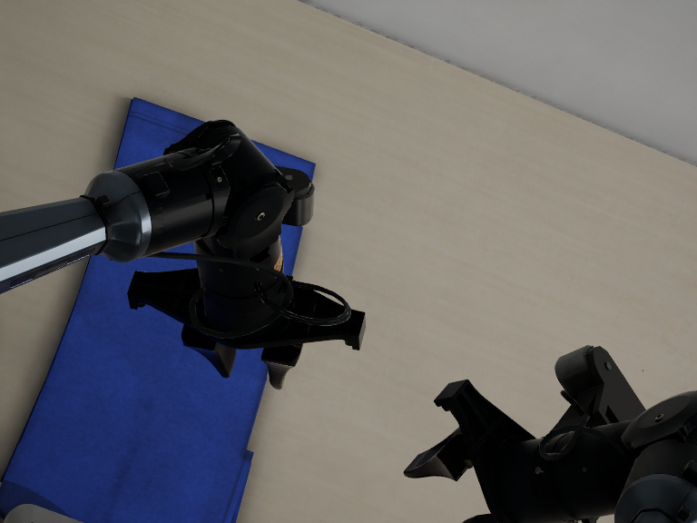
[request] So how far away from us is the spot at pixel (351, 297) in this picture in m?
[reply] 1.94
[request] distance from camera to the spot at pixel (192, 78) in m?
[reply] 1.98
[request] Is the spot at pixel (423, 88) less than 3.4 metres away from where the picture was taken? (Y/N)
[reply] Y
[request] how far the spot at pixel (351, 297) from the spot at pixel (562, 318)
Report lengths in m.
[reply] 0.18
